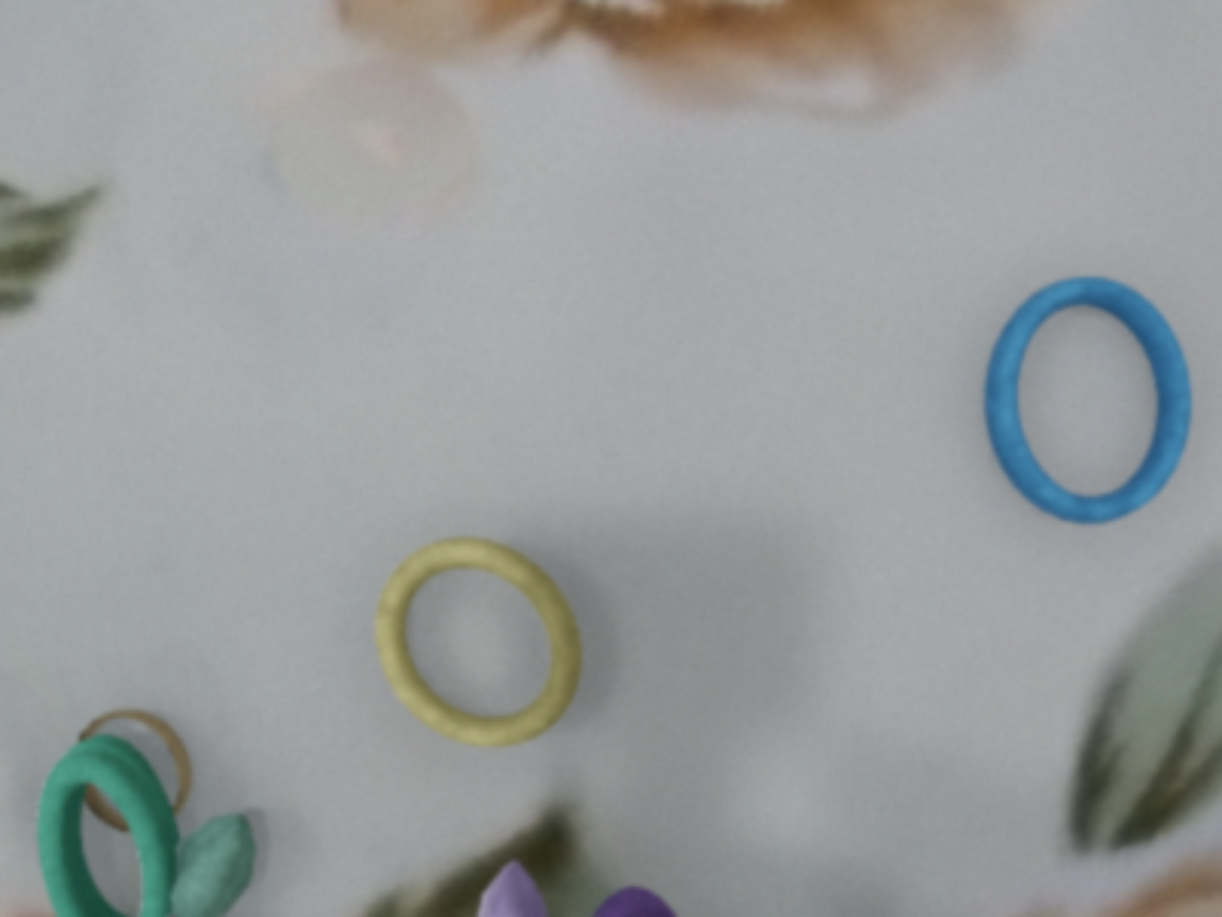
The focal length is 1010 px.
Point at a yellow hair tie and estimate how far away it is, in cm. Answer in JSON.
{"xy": [397, 595], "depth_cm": 14.6}
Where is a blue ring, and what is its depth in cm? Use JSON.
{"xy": [1040, 309], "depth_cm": 15.0}
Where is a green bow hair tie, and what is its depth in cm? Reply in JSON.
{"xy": [208, 857], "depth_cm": 13.7}
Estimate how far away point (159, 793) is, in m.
0.144
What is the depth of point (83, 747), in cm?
13.9
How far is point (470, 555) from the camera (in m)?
0.146
